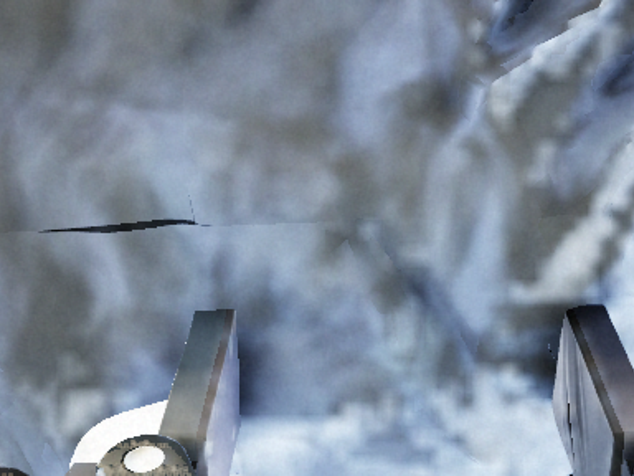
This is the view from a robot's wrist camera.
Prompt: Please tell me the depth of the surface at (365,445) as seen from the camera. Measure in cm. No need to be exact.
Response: about 17 cm

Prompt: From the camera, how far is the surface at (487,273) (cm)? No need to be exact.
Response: about 15 cm

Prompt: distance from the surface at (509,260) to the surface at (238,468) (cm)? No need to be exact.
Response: about 7 cm

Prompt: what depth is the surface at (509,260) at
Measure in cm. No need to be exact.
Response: about 15 cm

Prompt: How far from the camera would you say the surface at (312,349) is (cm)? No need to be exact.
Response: about 16 cm

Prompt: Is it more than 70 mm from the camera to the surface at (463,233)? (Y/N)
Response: Y

